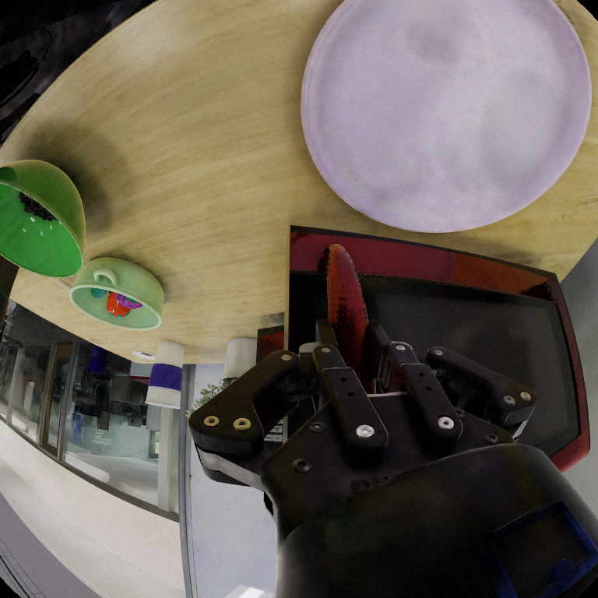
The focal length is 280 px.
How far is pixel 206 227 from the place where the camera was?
291 mm

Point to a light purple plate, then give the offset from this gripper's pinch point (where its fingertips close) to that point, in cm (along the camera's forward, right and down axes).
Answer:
[490, 143], offset (0.3, 13.5, -15.4)

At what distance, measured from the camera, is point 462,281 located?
0.780 feet

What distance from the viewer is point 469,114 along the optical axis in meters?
0.156

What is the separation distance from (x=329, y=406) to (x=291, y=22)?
0.208m

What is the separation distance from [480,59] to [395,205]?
0.523ft

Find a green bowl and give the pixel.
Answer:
(34, 240)

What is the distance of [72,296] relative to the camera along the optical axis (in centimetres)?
31.9

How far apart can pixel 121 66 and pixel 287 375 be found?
23.2cm

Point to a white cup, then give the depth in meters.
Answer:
(163,371), 0.600 meters

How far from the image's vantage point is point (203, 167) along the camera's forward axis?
219mm

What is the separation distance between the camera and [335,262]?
0.182 m

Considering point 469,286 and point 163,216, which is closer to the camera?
point 469,286

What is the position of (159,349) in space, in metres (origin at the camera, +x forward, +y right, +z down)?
(0.633, -0.347, 0.125)

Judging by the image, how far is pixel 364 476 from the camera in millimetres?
62

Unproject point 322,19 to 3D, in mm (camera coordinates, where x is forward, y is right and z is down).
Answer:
(111, 14, -171)

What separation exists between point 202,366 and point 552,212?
983 mm

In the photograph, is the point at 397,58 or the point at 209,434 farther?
the point at 397,58

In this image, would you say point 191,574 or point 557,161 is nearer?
point 557,161

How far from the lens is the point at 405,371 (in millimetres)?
101
